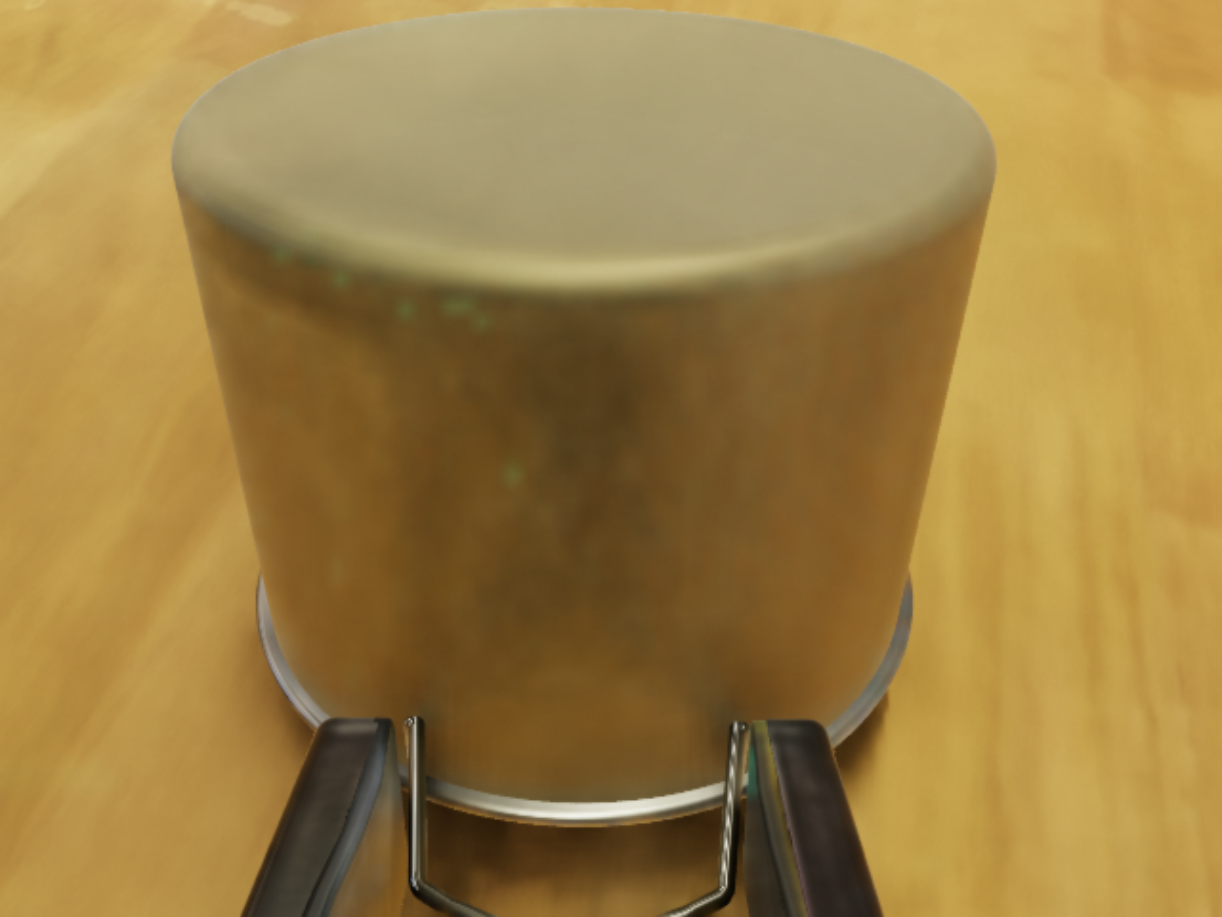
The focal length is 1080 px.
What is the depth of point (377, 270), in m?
0.090
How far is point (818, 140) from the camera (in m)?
0.113
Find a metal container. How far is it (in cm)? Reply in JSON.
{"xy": [682, 386], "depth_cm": 9.3}
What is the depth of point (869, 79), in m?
0.131
